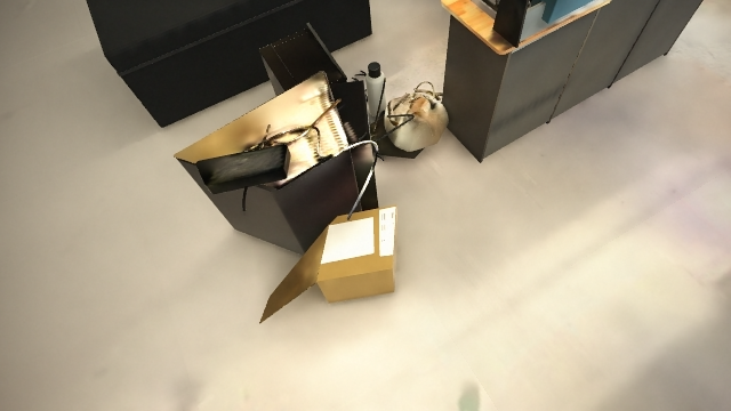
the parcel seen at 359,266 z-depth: 1.3 m
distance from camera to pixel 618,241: 1.5 m
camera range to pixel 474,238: 1.5 m
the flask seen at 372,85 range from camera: 1.7 m
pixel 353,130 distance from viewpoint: 1.2 m
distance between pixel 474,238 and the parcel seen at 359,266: 0.5 m
